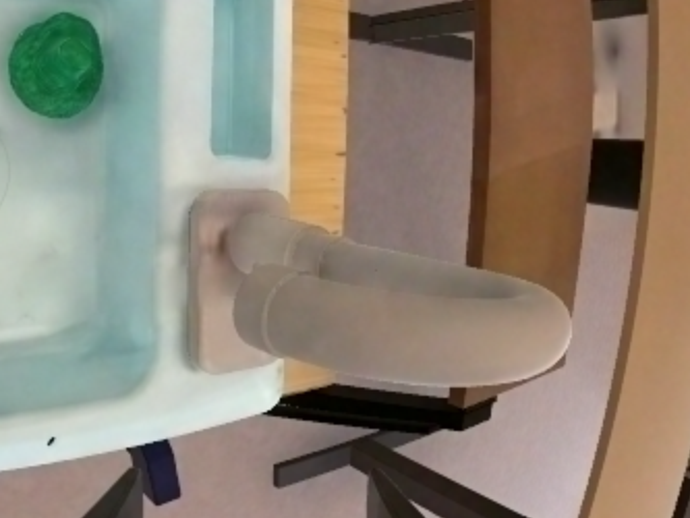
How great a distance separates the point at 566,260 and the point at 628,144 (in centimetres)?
152.3

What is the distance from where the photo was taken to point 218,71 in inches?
12.47

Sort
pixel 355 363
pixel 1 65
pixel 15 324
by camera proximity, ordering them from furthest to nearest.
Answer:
pixel 15 324 > pixel 1 65 > pixel 355 363

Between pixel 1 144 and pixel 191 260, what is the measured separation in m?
0.11

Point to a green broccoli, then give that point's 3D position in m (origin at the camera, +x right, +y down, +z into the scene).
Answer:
(42, 63), at (-0.131, -0.085, 0.247)

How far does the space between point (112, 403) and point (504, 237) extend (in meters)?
0.29

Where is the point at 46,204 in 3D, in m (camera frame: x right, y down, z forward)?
(-0.146, -0.026, 0.289)

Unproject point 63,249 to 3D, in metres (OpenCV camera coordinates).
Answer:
(-0.141, -0.004, 0.298)

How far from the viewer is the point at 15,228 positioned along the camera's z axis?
28.0 centimetres

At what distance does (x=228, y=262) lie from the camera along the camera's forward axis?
0.29m

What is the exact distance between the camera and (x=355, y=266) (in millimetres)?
230

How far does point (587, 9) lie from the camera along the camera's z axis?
491 millimetres

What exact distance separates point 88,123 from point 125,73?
0.04 meters

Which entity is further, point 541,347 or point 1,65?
point 1,65

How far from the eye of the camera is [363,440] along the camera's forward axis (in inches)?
62.84

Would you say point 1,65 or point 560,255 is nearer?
point 1,65

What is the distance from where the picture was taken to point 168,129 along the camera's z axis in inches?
10.43

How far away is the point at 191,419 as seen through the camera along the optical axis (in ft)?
0.97

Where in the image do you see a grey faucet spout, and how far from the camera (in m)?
(405, 301), 0.133 m
